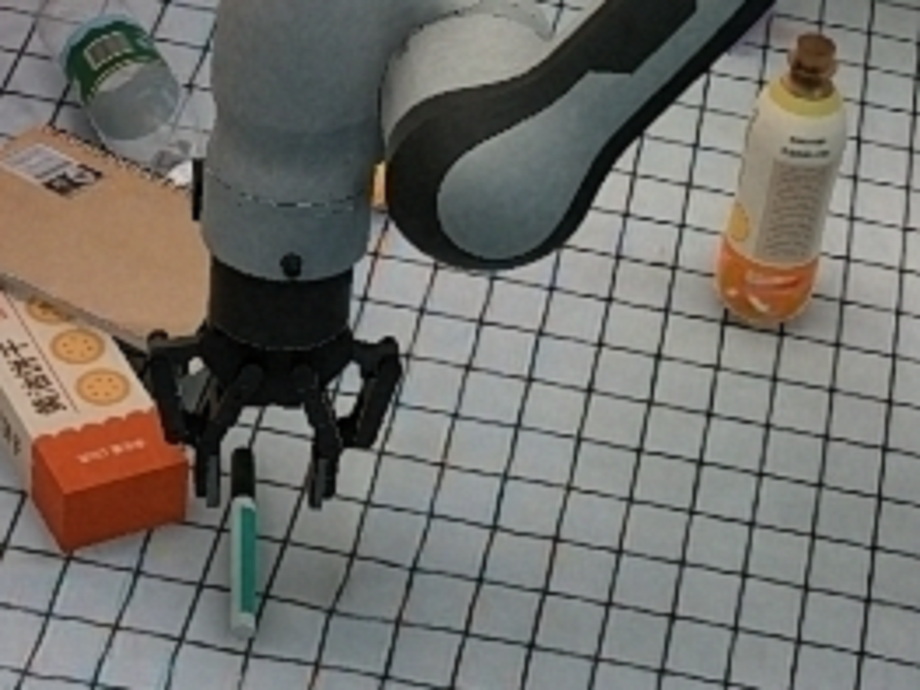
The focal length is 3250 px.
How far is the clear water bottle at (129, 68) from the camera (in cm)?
208.4
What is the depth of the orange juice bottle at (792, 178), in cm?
206.5
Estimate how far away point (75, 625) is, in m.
1.805
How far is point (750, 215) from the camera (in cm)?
206.3
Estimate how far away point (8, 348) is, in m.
1.907
